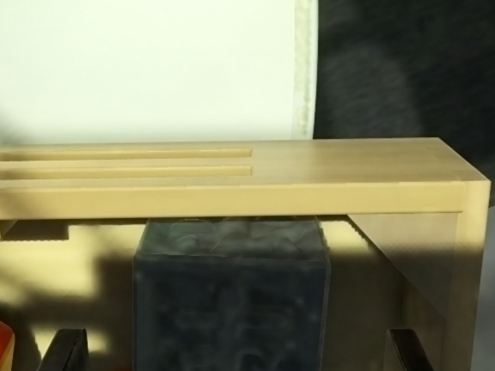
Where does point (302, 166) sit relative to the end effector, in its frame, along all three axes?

Go 0.019 metres right, 0.042 metres up and 0.025 metres forward.

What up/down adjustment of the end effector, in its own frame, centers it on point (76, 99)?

The up/down move of the end effector in its own frame that lines it up with point (76, 99) is 0.055 metres up.

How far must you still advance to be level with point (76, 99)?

0.060 metres more.

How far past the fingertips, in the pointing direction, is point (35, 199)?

Approximately 0.008 metres.

